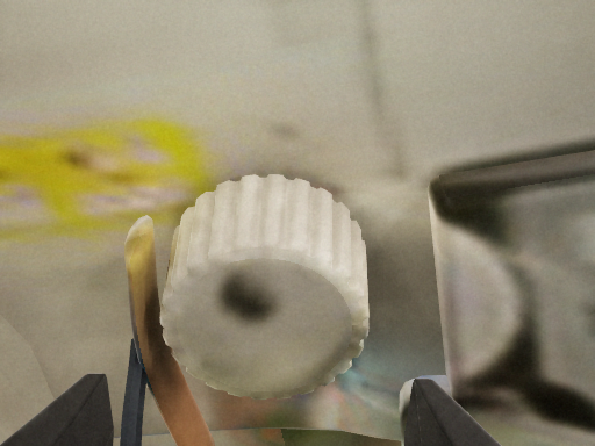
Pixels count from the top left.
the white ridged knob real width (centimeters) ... 3.7
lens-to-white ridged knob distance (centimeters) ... 11.8
